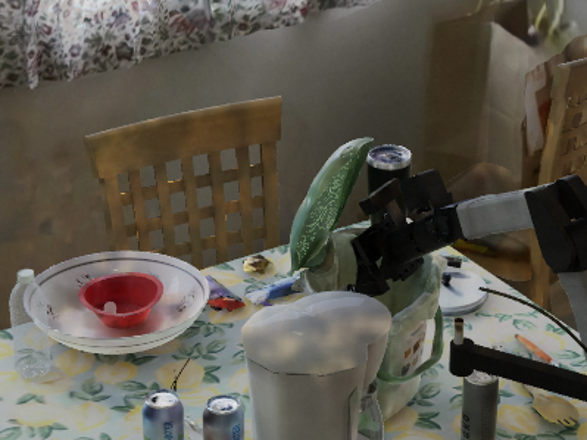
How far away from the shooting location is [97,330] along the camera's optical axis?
3.235 meters

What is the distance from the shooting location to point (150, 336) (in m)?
3.092

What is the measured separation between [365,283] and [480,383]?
253 millimetres

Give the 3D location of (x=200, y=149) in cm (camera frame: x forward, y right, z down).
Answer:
(363.8, -18.7, -14.2)

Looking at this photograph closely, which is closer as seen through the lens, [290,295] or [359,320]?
[359,320]

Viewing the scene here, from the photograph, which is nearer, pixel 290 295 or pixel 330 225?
pixel 330 225

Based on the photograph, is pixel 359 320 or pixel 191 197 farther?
pixel 191 197

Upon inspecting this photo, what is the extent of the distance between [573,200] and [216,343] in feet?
2.798

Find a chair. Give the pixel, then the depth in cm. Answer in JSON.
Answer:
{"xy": [253, 130], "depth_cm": 366.3}

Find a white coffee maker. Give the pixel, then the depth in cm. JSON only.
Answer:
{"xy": [343, 348], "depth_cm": 259.2}

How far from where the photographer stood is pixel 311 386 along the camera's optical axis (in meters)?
2.572

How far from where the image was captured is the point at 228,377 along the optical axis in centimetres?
310.5

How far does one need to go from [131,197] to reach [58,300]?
362 mm

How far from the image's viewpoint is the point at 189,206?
365.2 cm

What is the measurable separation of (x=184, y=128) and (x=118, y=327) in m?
0.546

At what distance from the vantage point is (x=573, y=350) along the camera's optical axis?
125.18 inches

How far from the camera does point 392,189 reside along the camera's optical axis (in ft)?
9.448

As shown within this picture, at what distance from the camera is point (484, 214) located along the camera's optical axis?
2694 mm

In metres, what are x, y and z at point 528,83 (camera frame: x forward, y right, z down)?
(4.125, 0.539, -0.313)
